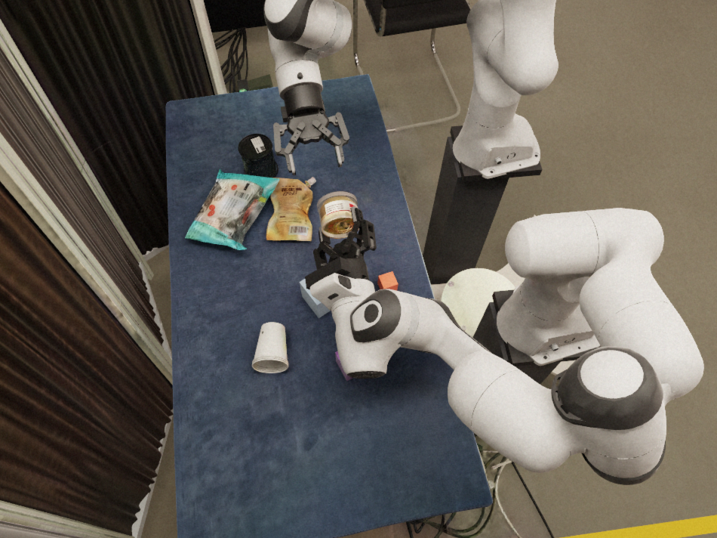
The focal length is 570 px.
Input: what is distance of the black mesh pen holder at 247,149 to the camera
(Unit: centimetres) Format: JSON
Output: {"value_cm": 139}
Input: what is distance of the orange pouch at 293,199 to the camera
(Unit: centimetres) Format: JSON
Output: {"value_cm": 140}
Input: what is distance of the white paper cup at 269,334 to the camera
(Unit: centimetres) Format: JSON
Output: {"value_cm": 118}
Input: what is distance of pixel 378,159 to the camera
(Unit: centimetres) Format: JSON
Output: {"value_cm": 149}
